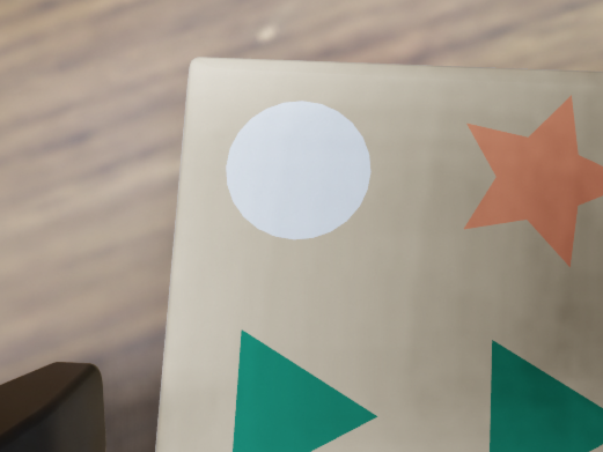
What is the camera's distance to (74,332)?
148mm

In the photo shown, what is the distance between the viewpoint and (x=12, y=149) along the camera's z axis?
0.507 ft

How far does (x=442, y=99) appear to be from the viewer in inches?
3.60

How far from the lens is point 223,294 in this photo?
3.50 inches

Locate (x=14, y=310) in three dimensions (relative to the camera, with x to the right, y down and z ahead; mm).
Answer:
(-36, 11, 149)

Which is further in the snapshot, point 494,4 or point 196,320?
point 494,4

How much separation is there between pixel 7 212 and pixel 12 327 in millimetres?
15

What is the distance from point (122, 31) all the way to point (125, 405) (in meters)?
0.050

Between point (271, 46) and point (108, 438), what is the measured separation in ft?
0.179

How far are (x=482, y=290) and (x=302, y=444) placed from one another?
0.018 m

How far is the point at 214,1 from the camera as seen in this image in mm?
158

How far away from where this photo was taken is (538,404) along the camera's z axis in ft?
0.278

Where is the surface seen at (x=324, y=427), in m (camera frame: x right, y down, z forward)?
(0.002, 0.015, 0.086)

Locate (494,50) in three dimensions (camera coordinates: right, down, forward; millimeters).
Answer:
(25, -23, 153)

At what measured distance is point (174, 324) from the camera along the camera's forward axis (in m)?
0.089

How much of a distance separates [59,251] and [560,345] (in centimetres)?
8.2

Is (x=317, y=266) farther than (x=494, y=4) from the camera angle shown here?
No

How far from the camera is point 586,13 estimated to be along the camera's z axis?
153mm

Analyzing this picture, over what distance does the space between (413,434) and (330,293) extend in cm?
1.2

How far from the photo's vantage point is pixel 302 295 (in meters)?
0.088
